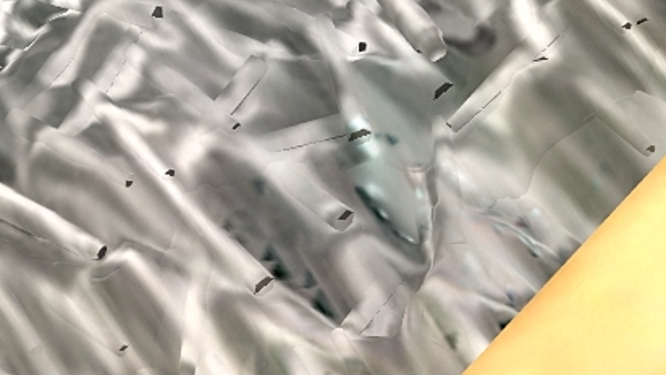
Camera-to-surface at (362, 151) range?
0.825 meters.
Please verify whether the lens is less than 2 meters from the surface at (155, 338). Answer yes or no.
Yes.
The surface at (113, 291) is how far from the camera?
0.815 meters.
In this picture, how far from the camera is the surface at (539, 286)?
0.812 meters.
Give me the depth of the surface at (658, 41).
0.825 meters.
Estimate how far the surface at (658, 41) lies from the surface at (362, 151) in the physical scene.
0.046 meters.
1 meter — is the surface at (139, 170) closer than that to the camera? Answer yes or no.
Yes.
does the surface at (471, 269) sit further than 2 meters away from the lens
Answer yes or no.
No.
